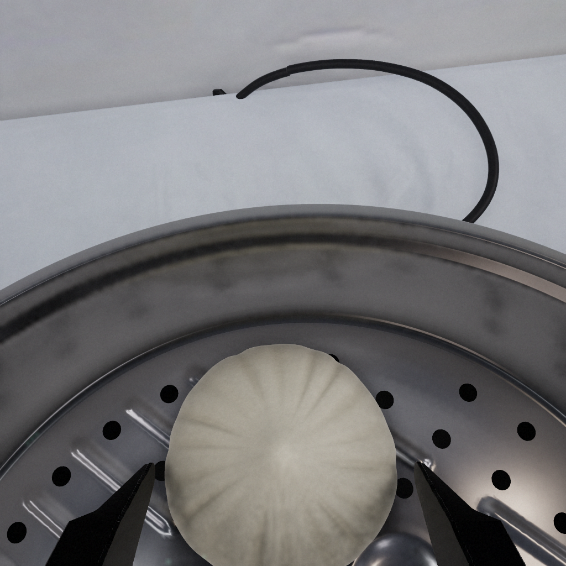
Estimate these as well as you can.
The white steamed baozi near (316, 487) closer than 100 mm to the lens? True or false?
False.
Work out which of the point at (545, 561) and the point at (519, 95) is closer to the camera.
point at (545, 561)
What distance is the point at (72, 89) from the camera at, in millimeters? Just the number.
407
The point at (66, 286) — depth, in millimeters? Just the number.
141
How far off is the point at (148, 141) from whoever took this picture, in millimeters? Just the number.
402
